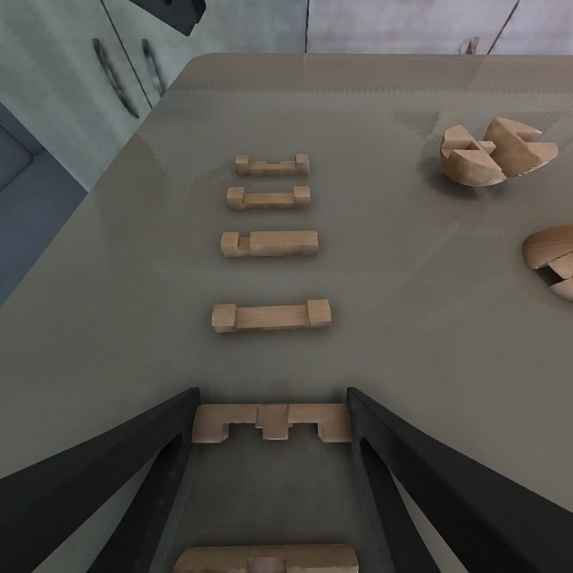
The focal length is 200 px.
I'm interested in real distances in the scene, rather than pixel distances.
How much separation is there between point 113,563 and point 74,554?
46mm

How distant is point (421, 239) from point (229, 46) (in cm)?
57.7

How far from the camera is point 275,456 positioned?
0.08 meters

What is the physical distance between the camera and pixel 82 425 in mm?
85

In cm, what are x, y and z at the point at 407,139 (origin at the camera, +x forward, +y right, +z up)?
(19.1, 11.4, 13.8)

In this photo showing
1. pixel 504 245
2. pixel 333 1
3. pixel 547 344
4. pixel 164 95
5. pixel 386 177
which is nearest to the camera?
pixel 547 344

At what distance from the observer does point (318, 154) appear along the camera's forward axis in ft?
0.59

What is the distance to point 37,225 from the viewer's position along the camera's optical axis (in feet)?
2.76

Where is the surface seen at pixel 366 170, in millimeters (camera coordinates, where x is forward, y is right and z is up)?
(168, 66, 96)

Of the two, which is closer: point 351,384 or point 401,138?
point 351,384

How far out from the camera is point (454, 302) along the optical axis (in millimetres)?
111

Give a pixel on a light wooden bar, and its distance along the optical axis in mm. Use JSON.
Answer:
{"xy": [286, 246], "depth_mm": 118}

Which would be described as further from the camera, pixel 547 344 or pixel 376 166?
pixel 376 166

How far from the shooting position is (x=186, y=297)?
113mm

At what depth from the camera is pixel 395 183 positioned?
0.526ft

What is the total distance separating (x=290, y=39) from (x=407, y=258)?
0.56 meters

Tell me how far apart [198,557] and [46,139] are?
97.1 cm

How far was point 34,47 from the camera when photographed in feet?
1.39
